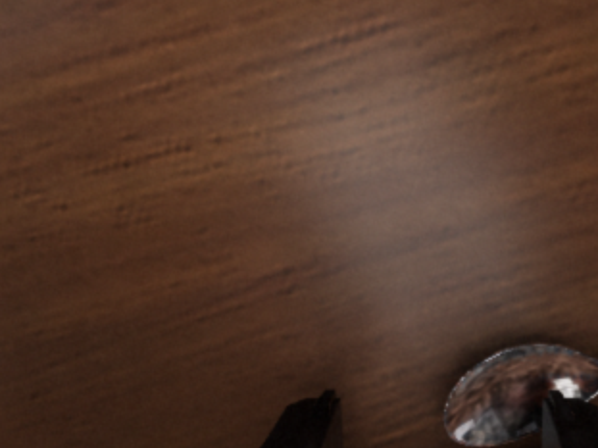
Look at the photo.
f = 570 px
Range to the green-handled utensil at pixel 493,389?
156 millimeters

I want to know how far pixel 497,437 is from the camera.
160 millimeters

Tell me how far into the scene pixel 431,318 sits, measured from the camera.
158 millimeters

